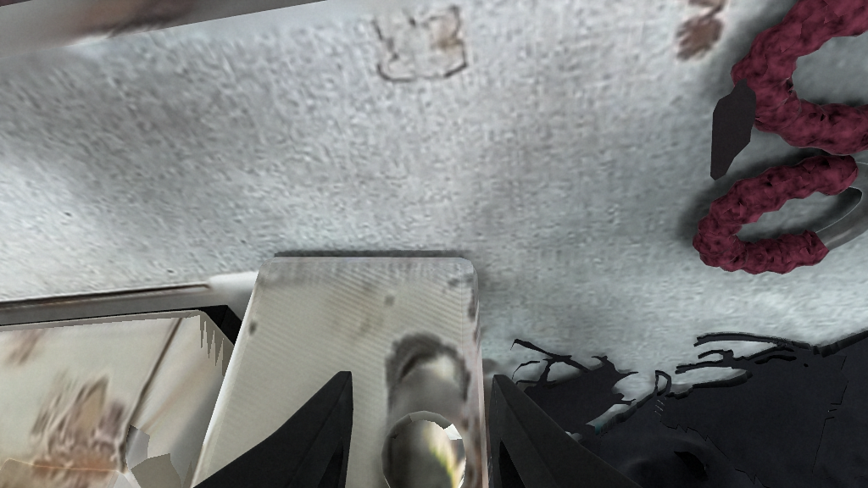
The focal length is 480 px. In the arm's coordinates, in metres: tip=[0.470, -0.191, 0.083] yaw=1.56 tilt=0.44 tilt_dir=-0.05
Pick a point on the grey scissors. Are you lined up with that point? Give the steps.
Grey scissors: at (802, 28)
Spot straight below the gripper: (428, 215)
Offset right in the picture ≈ 0.072 m
Offset up in the picture ≈ 0.069 m
Picture right, in the arm's axes = (cos(yaw), sin(yaw)) = (cos(1.56), sin(1.56)) = (0.011, 1.000)
Picture up, in the arm's axes = (-sin(yaw), cos(yaw)) = (-1.000, 0.011)
Move = offset right × picture right + offset up × picture up = 0.072 × (0.011, 1.000) + 0.069 × (-1.000, 0.011) = (-0.068, 0.073) m
Goal = tip + move = (0.470, -0.191) + (-0.068, 0.073) = (0.402, -0.118) m
Length of the move = √((-0.068)² + 0.073²) = 0.100 m
Lined up (within 0.02 m)? 0.100 ≥ 0.02, so no
